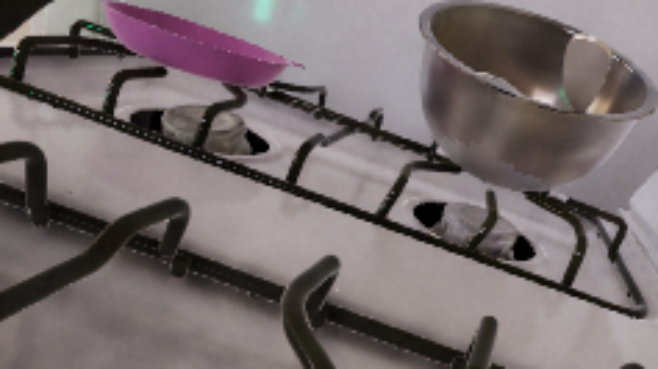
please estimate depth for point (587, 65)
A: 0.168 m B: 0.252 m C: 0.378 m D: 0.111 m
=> B
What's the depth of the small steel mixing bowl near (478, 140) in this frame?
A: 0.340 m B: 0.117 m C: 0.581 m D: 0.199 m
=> A
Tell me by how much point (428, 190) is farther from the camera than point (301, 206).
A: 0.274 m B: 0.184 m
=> B
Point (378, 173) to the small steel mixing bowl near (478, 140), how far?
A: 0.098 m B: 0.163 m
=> B
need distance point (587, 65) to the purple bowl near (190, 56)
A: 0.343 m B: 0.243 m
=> B
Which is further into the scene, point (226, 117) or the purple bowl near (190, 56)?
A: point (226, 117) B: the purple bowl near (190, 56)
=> A
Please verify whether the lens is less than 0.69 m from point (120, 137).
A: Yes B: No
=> A
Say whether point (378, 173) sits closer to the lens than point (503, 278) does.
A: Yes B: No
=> B
